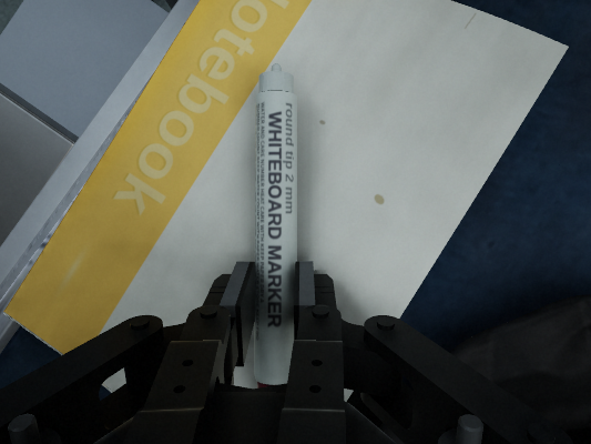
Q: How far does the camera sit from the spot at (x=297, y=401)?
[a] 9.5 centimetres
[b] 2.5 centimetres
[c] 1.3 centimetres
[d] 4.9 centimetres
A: [a] 9.5 centimetres
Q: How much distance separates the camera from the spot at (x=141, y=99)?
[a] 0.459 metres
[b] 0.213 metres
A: [b] 0.213 metres
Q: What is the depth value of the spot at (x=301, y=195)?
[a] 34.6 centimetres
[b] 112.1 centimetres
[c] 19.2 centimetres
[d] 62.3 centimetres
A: [c] 19.2 centimetres
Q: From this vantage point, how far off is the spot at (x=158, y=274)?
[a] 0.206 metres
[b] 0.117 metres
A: [a] 0.206 metres
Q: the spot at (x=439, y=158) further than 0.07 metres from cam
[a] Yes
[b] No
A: [a] Yes
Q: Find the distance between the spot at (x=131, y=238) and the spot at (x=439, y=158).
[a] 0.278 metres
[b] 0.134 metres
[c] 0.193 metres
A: [b] 0.134 metres
